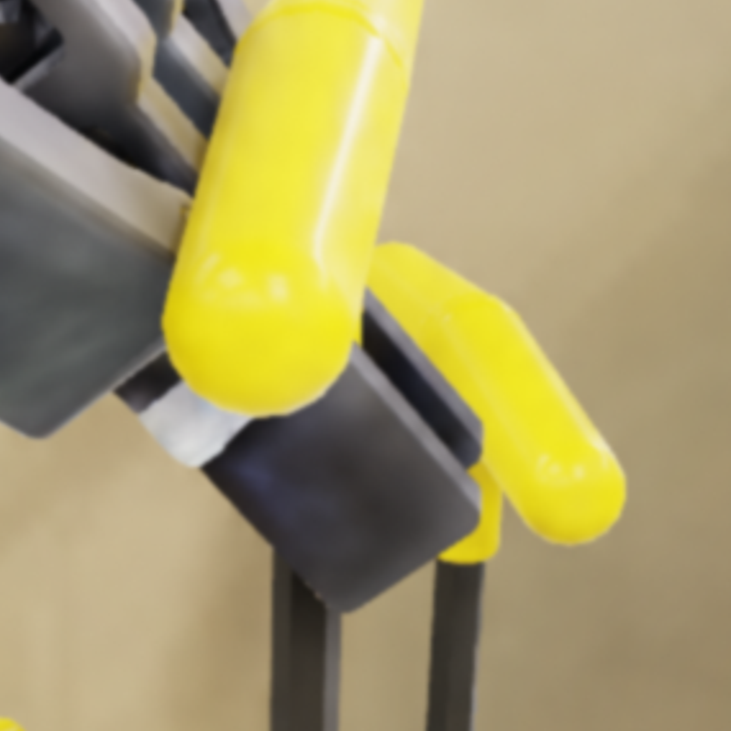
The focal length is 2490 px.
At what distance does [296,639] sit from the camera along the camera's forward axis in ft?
0.99

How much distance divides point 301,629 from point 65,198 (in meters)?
0.09

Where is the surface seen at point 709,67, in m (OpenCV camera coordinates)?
(0.081, -0.070, 0.587)

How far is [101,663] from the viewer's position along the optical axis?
1.926ft

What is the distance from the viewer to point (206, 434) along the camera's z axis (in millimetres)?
269

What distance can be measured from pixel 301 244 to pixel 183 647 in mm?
380

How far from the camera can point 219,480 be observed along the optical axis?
284 millimetres

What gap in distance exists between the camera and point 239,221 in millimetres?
225

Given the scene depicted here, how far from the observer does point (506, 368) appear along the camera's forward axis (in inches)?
16.78

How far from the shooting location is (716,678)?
647mm

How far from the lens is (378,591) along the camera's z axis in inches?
11.36

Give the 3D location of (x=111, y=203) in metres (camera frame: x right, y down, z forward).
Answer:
(-0.024, -0.015, 0.237)
